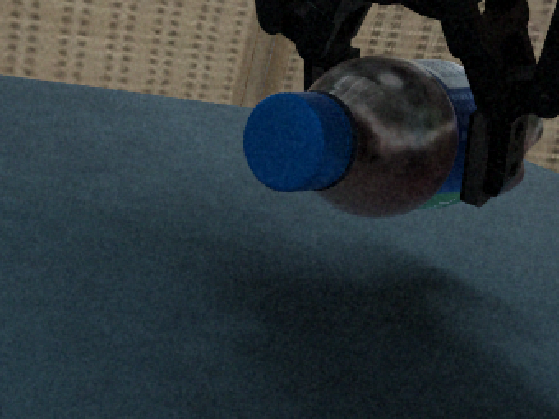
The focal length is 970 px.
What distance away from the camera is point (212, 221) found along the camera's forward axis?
1.391ft

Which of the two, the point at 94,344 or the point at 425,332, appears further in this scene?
the point at 425,332

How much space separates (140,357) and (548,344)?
0.176m

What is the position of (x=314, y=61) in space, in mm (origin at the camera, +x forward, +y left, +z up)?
(359, -13, 55)

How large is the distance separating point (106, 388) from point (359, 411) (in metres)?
0.073

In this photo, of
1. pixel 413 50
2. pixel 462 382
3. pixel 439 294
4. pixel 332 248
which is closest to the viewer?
pixel 462 382

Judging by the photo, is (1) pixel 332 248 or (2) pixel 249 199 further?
(2) pixel 249 199

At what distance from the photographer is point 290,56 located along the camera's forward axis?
1231 mm

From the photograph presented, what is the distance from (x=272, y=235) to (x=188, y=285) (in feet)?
0.300

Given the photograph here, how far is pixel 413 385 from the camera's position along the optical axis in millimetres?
304

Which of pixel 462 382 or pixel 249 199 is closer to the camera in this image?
pixel 462 382

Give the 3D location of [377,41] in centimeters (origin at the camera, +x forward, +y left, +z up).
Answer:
(114.0, -11.5, 19.7)

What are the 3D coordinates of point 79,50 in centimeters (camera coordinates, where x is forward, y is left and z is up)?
(106.0, 22.0, 17.5)

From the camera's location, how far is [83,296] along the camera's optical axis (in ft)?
1.002

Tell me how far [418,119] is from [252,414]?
0.378ft

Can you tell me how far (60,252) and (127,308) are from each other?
4.7 centimetres

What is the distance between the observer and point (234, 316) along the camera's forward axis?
1.056ft

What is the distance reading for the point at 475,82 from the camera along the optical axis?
12.59 inches

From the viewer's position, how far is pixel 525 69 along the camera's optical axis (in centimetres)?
32.3

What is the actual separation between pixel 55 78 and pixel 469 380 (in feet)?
2.684

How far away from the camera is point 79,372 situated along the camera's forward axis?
10.07 inches

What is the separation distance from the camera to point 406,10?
43.76 inches

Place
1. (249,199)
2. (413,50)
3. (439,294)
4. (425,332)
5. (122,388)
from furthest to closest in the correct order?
(413,50)
(249,199)
(439,294)
(425,332)
(122,388)
